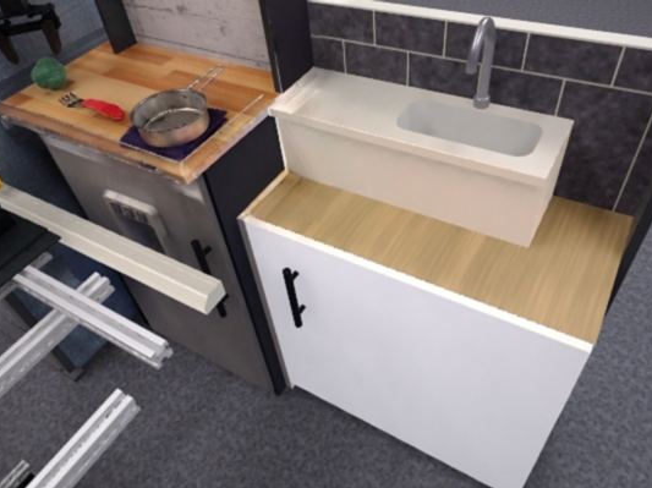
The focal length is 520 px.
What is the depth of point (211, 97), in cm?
73.6
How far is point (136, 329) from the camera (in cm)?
45.7
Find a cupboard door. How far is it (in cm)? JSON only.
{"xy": [417, 360], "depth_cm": 72.4}
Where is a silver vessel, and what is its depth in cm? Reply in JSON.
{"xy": [171, 109], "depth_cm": 70.2}
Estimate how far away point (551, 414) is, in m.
0.640
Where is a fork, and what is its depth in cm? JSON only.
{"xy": [107, 111], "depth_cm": 70.7}
